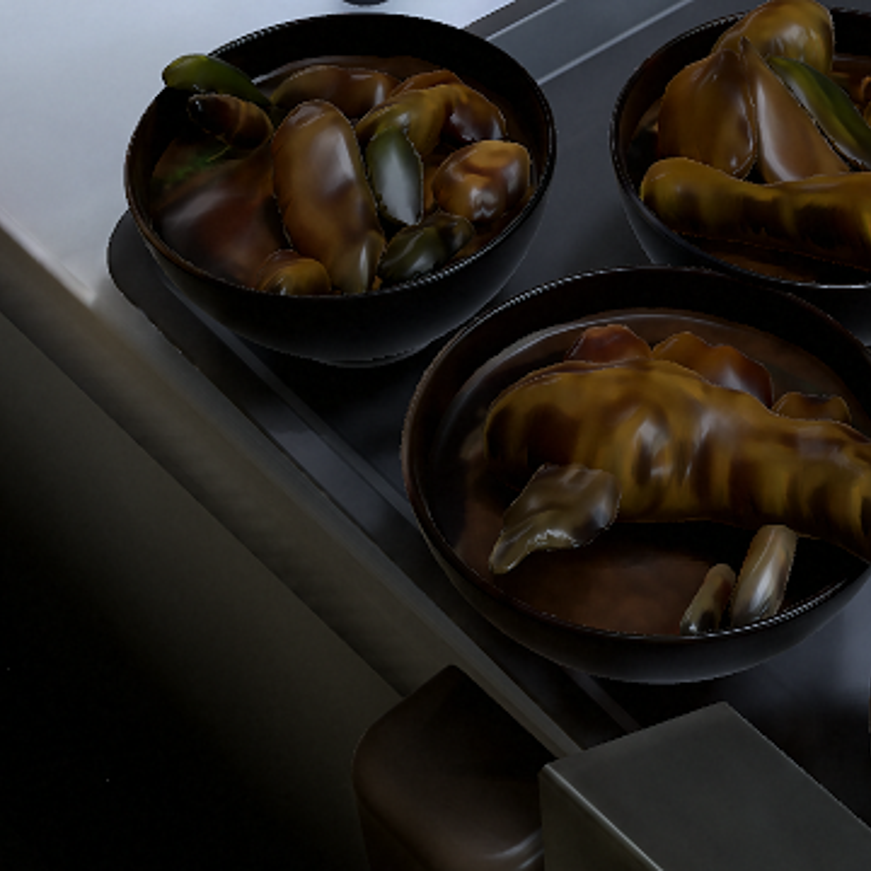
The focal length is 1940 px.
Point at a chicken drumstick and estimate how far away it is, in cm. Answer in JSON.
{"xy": [816, 468], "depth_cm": 39.4}
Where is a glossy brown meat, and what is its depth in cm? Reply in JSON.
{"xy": [826, 226], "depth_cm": 45.6}
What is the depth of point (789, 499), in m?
0.395
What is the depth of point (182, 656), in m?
0.685
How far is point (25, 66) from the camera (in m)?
0.586
